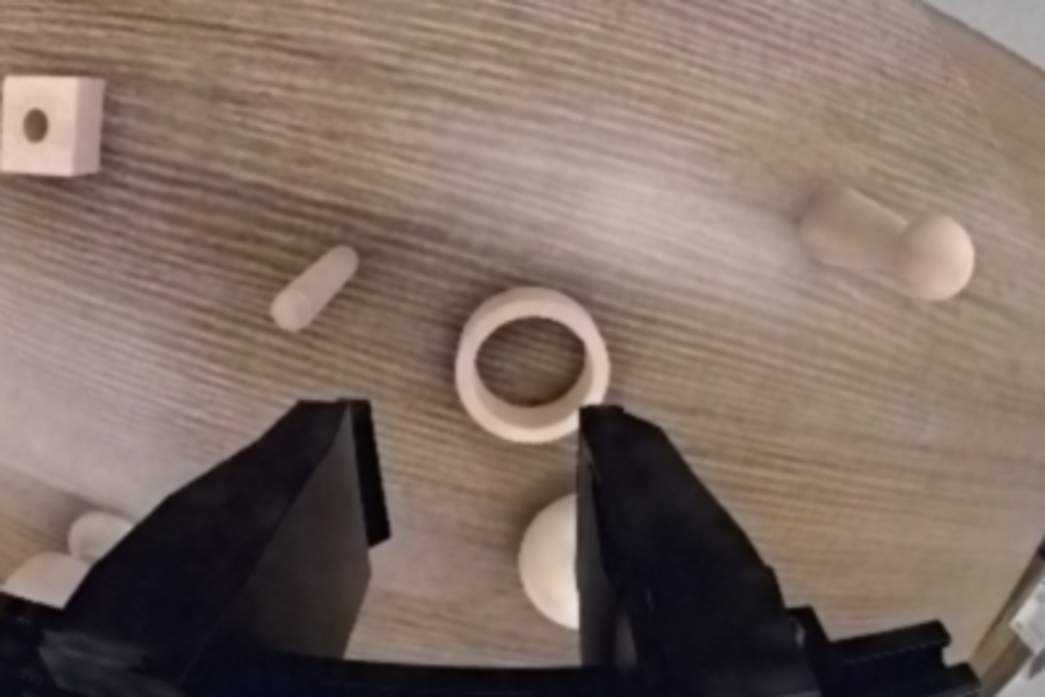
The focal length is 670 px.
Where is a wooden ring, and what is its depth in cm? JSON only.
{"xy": [543, 301], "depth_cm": 17.1}
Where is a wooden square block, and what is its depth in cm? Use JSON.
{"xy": [38, 124], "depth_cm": 16.1}
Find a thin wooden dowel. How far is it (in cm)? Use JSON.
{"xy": [306, 306], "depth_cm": 13.3}
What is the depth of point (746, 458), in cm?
20.0
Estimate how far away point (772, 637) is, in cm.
4.4
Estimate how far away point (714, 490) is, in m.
0.20
